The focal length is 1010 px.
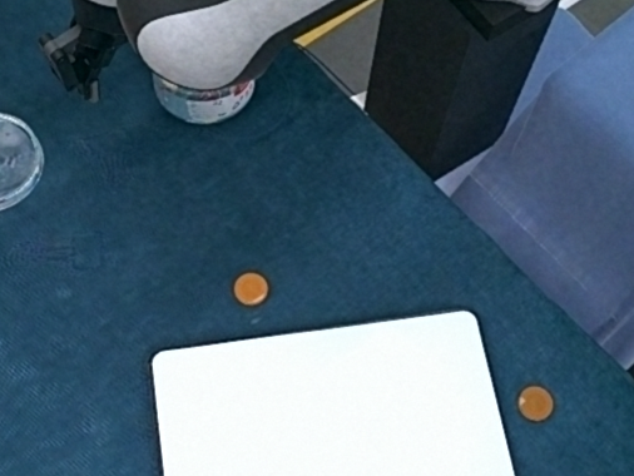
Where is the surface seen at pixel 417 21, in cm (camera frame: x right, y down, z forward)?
(11.6, -24.8, 116.4)

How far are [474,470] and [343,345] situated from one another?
0.16 metres

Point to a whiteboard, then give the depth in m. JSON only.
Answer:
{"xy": [292, 436], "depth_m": 0.875}

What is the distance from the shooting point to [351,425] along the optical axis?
34.75 inches

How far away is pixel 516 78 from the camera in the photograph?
1.27m

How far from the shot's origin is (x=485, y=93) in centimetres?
124.5

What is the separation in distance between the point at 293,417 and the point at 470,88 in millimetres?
504

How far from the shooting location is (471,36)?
108.6 centimetres

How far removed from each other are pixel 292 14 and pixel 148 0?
0.09 meters

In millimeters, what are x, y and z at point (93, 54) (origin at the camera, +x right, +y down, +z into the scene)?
(-185, -151, 838)

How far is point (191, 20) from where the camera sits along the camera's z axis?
1.933 feet

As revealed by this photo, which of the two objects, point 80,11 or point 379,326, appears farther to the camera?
point 379,326

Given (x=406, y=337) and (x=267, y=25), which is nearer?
(x=267, y=25)

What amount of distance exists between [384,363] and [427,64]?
1.423ft

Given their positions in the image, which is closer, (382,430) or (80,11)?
(80,11)

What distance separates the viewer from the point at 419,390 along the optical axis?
2.954ft

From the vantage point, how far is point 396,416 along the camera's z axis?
34.98 inches

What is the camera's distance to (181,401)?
0.88m
